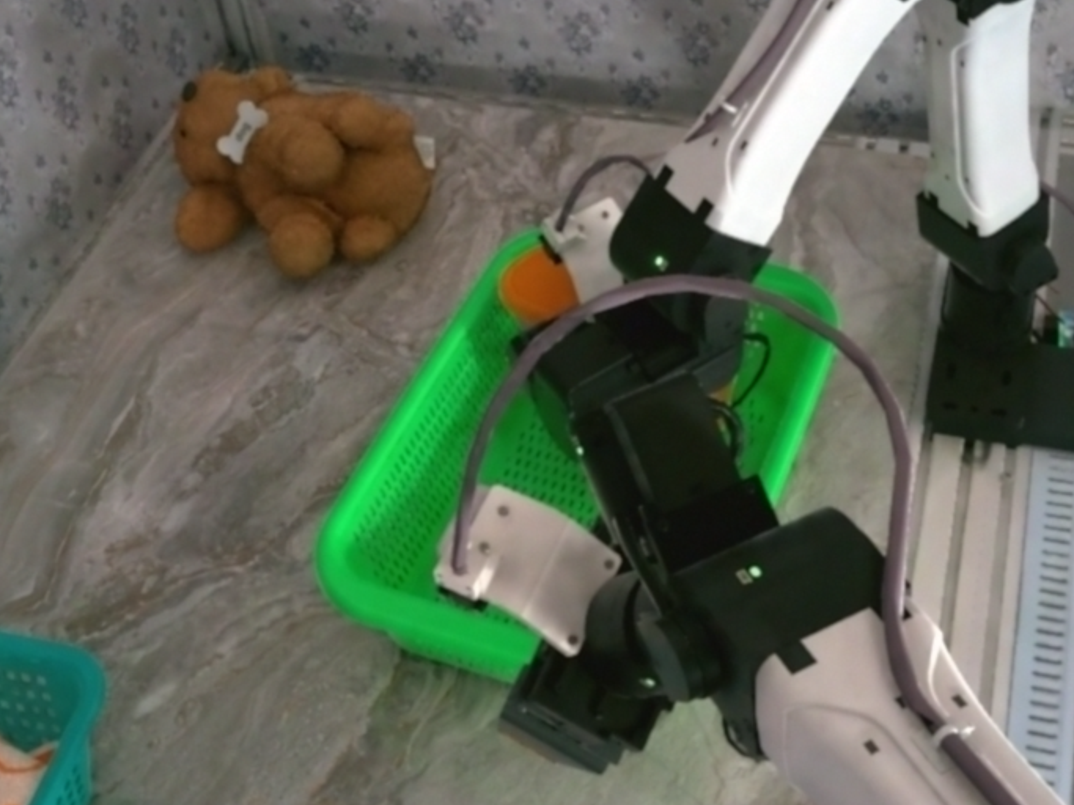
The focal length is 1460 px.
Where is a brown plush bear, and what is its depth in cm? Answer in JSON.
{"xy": [283, 169], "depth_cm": 116.6}
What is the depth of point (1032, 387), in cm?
107.8
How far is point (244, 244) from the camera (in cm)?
126.3
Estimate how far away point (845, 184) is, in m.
1.271
